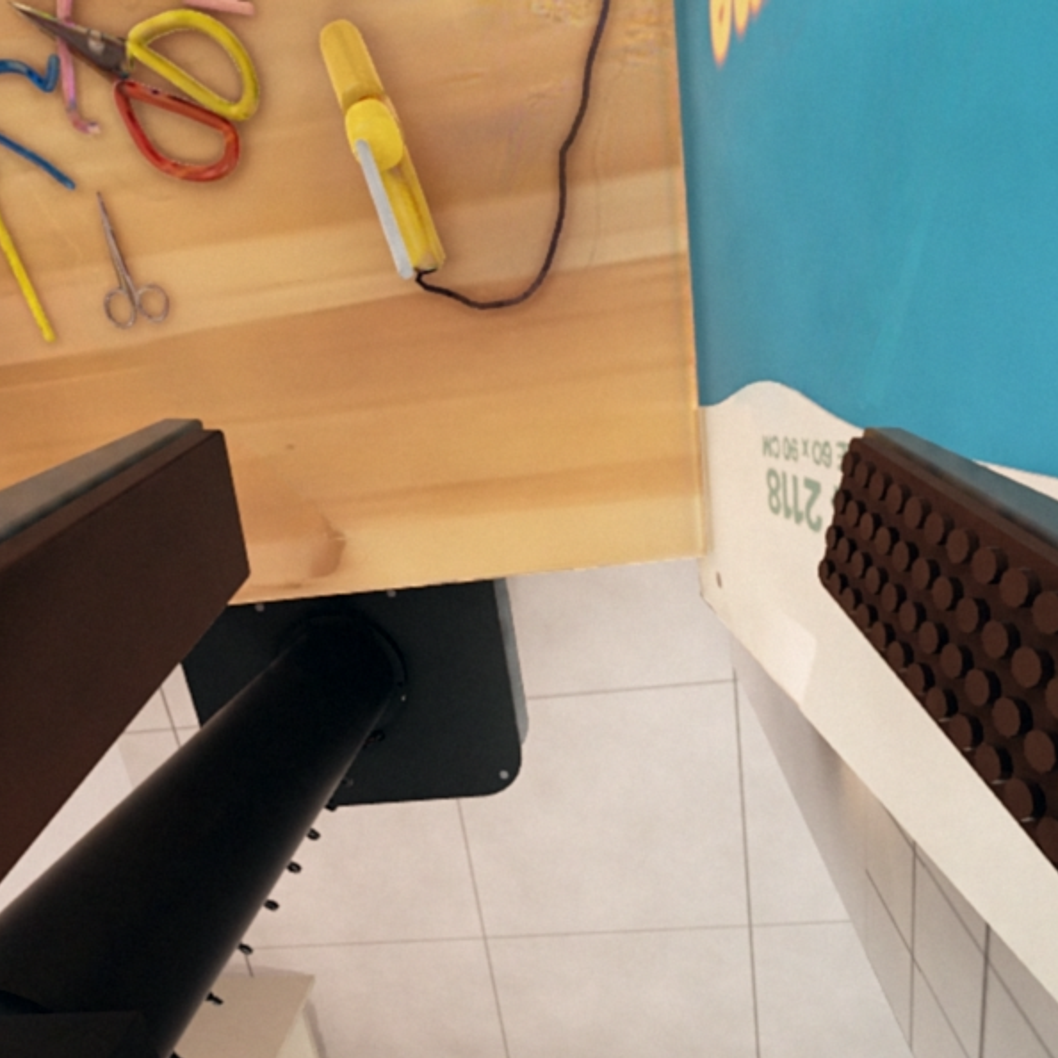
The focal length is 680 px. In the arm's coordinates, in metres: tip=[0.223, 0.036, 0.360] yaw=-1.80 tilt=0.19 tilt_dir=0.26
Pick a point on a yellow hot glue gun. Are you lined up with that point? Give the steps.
Yellow hot glue gun: pixel (360, 102)
Where the gripper would land: (582, 388)
Gap right in the image ≈ -0.124 m
Gap up in the image ≈ 0.153 m
Image right, in the arm's axes = (cos(yaw), sin(yaw)) = (cos(-1.80), sin(-1.80)) = (-0.227, -0.974)
Image up, in the arm's axes = (-sin(yaw), cos(yaw)) = (0.974, -0.227)
Move = gap right * image right + gap up * image up = -0.124 * (-0.227, -0.974) + 0.153 * (0.974, -0.227) = (0.177, 0.086) m
Target = tip + move = (0.223, 0.036) + (0.177, 0.086) = (0.400, 0.122) m
Distance to move = sqrt(0.177^2 + 0.086^2) = 0.197 m
Lined up (within 0.02 m)? 0.197 >= 0.02, so no
